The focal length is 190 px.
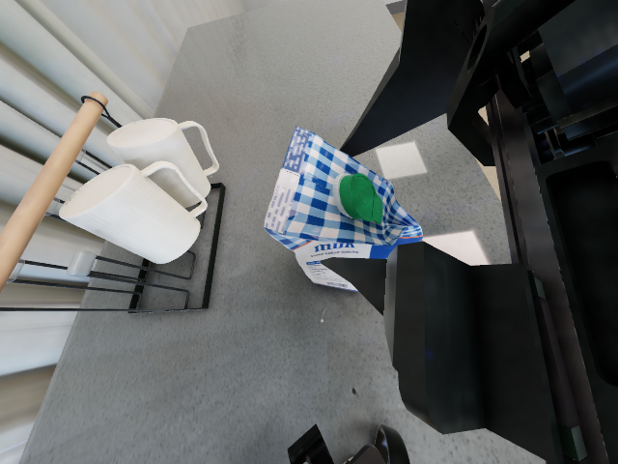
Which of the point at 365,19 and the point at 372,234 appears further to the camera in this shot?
the point at 365,19

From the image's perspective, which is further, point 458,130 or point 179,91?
point 179,91

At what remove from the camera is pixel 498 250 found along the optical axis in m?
0.257

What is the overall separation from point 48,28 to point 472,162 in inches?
32.02

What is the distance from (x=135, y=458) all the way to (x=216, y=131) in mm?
555

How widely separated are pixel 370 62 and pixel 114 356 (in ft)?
2.503

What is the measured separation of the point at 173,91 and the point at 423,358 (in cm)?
77.5

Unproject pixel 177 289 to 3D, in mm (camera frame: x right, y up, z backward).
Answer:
(-190, -83, -268)

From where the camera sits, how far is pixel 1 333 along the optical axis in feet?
0.856

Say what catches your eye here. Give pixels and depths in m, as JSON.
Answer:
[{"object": "black metal cup rack", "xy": [30, 219], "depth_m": 0.160}]

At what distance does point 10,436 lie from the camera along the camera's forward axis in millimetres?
255

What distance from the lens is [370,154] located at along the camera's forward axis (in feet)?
1.149

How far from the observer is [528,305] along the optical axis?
3.2 cm

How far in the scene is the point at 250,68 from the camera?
0.523m

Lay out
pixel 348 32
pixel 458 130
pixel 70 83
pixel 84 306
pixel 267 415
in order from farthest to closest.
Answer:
pixel 348 32, pixel 70 83, pixel 84 306, pixel 267 415, pixel 458 130

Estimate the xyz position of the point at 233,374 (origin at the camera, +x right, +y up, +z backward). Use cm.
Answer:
(-10.0, -18.9, -24.7)

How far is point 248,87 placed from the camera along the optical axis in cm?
48.8

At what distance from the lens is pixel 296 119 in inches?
16.36
